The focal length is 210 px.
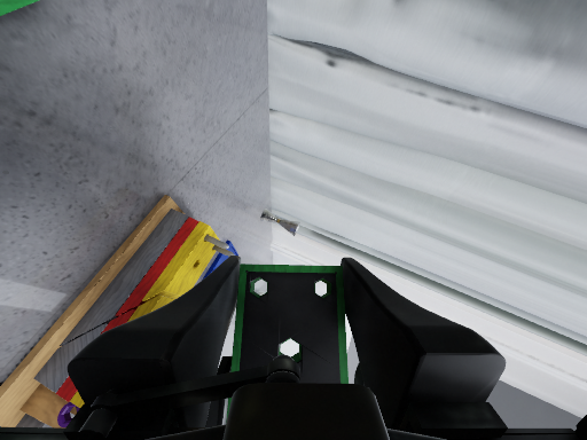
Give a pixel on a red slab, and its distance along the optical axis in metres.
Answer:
[189,224], 0.247 metres

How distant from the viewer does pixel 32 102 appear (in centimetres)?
12.5

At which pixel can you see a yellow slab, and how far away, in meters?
(175, 274), 0.222 meters

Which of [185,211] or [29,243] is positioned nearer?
[29,243]

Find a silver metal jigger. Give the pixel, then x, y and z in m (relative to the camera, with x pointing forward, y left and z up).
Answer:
(287,225), at (0.633, 0.019, -0.015)

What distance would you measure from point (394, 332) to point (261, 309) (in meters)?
0.07

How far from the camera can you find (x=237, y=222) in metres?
0.49

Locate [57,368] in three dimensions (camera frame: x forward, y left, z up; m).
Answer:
(0.183, 0.201, -0.127)

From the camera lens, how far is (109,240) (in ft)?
0.68

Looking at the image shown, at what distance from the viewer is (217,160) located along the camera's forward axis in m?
0.32

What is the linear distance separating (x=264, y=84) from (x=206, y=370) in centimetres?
40.2

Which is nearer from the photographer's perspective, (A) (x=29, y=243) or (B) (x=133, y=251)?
(A) (x=29, y=243)

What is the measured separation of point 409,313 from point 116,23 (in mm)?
242

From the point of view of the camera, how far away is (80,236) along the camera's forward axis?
180mm

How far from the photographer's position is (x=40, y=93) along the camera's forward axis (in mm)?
127

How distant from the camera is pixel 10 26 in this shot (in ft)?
0.35

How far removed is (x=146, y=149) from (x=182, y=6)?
12.7cm

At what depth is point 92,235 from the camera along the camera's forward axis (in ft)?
0.62

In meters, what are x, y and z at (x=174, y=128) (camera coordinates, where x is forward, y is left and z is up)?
(0.227, 0.125, 0.096)

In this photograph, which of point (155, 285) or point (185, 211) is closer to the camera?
point (155, 285)
